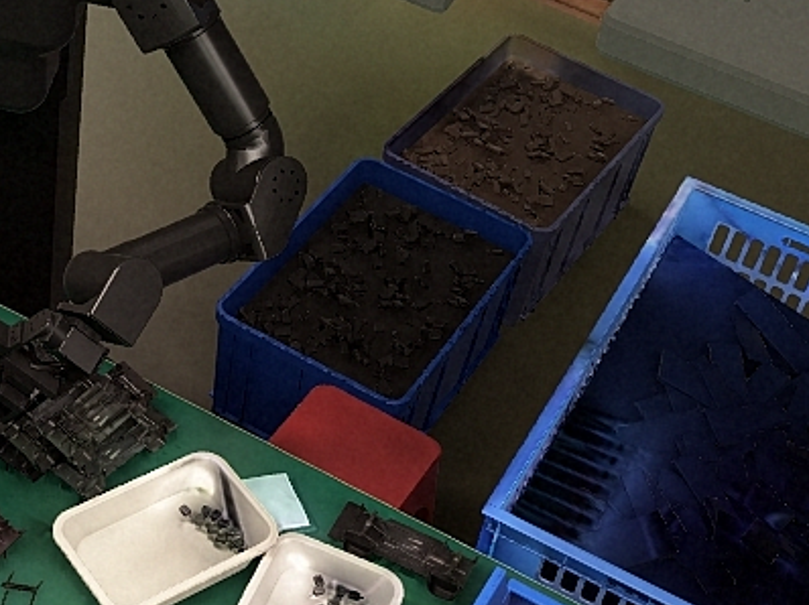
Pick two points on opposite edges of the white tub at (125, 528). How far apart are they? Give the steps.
True size ≈ 17.9 cm
Opposite edges: (138, 477), (196, 592)
Size in the image = sqrt((196 - 138)^2 + (592 - 477)^2) = 129 px
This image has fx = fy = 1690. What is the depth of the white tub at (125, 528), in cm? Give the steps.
Depth = focal length * true size / size in the image = 1690 * 17.9 / 129 = 234.5 cm
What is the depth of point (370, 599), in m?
2.241
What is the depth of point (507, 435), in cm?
349.3
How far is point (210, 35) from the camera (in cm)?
211.8
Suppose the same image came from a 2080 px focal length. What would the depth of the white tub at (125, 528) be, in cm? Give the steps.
Depth = focal length * true size / size in the image = 2080 * 17.9 / 129 = 288.6 cm
